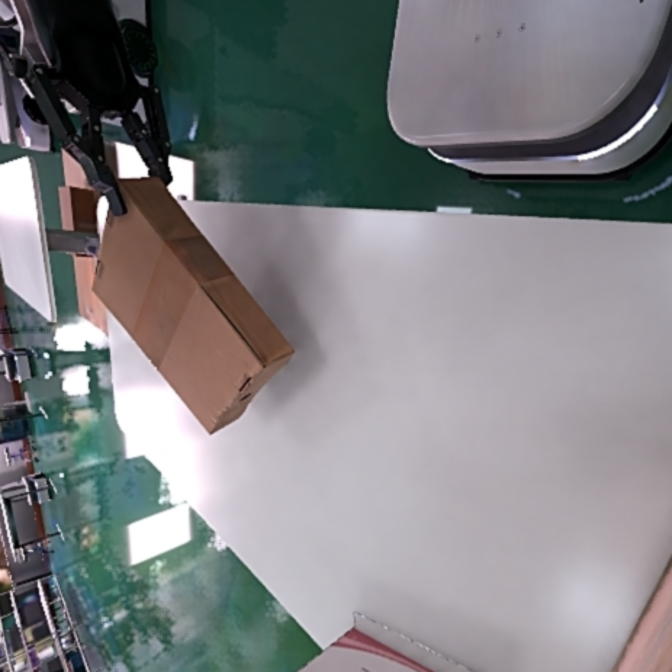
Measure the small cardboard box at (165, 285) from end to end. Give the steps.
True size ≈ 25.3 cm
Edge pixels: (107, 211), (253, 397)
Size in pixels = √((253 − 107)² + (397 − 211)²) = 236 px
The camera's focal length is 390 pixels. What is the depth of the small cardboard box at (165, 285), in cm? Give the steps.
Distance = focal length × true size ÷ size in pixels = 390 × 25.3 ÷ 236 = 41.8 cm
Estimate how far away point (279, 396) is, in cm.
55.1
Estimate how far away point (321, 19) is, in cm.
118.0
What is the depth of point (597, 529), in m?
0.294
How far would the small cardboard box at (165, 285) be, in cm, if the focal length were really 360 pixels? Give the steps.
Distance = focal length × true size ÷ size in pixels = 360 × 25.3 ÷ 236 = 38.6 cm
